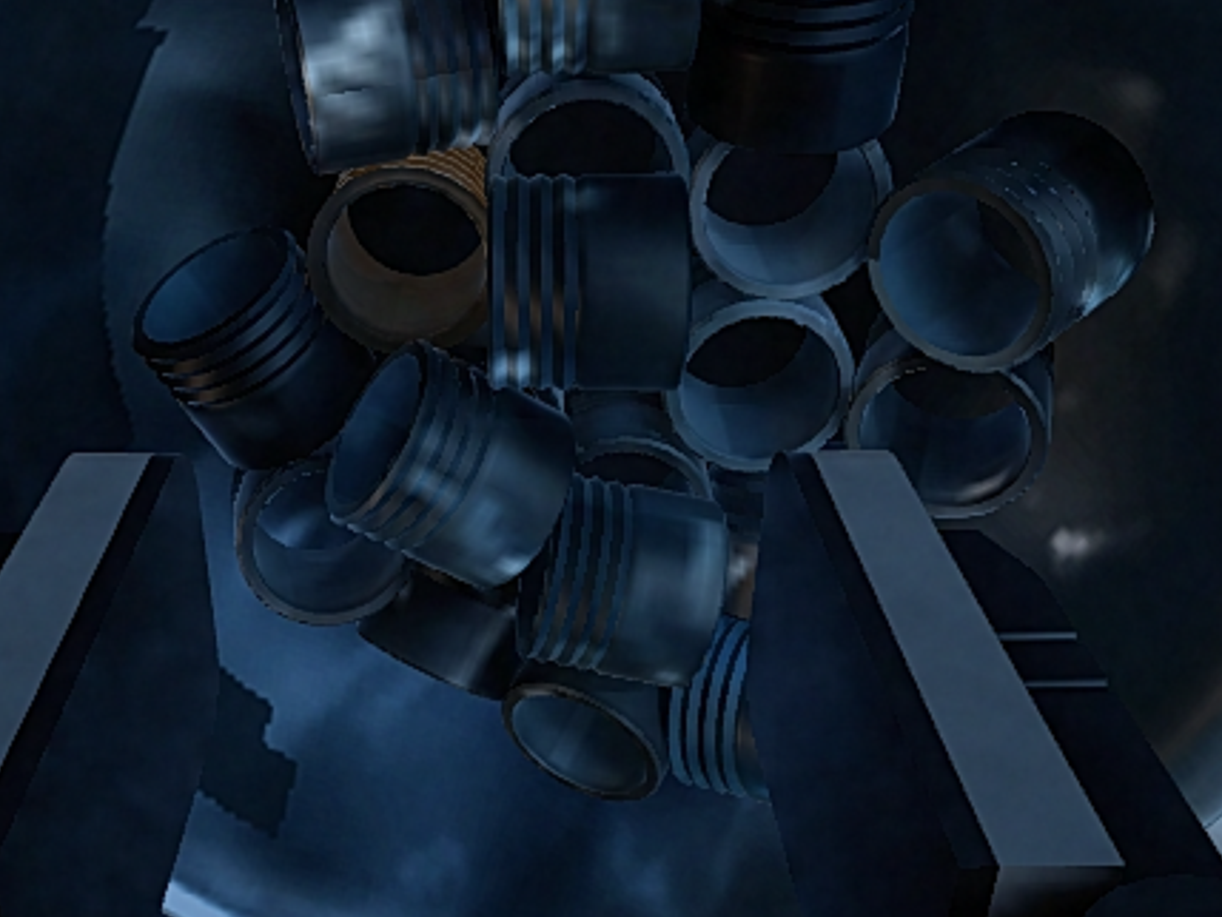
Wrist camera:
What does the steel sleeve at pixel <571, 300> measure across?
approximately 1.0 in
